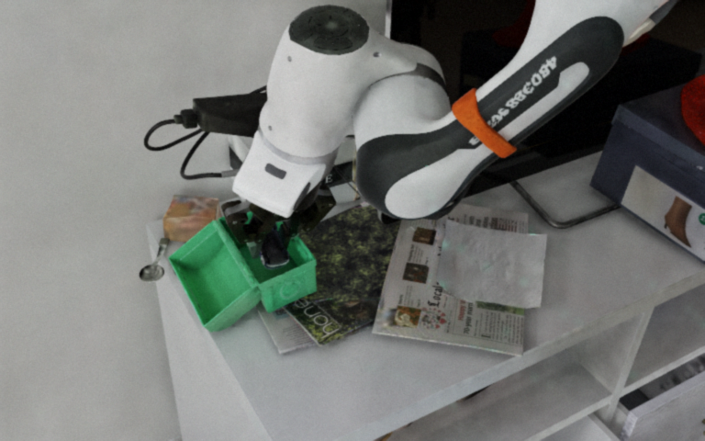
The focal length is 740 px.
I'd like the distance from the camera to the metal spoon @ (150, 273). Answer: 96.7 cm
I'd like the distance from the camera to the newspaper @ (417, 297). Answer: 93.6 cm
I'd like the distance from the camera to the spot at pixel (194, 407). Answer: 114.3 cm
I'd like the distance from the camera to the spot at pixel (222, 379). Answer: 90.3 cm
